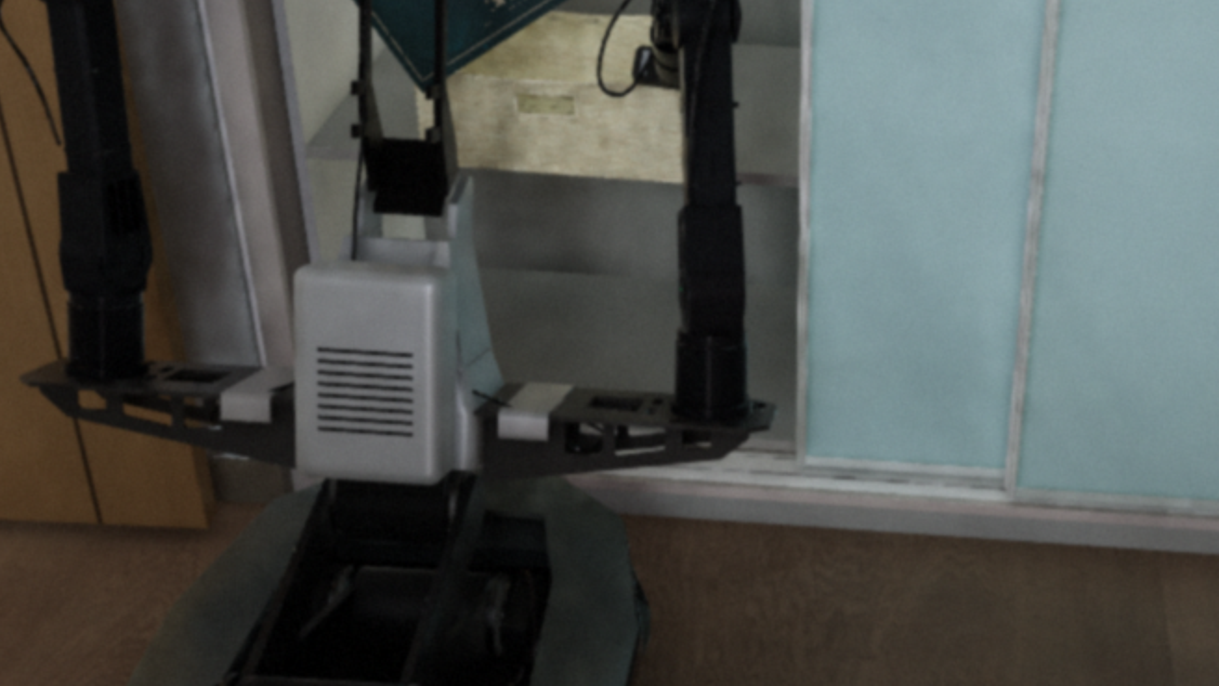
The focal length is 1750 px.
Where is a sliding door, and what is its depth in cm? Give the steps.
Location: (922, 60)
Opposite edges: (801, 55), (1040, 70)
Size in the image = sqrt((1040 - 801)^2 + (70 - 55)^2) = 239 px
Actual size: about 30.7 cm
Depth = focal length * actual size / size in the image = 1750 * 30.7 / 239 = 224.8 cm
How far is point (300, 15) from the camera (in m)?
2.379
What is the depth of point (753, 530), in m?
2.572
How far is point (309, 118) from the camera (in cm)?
243.9
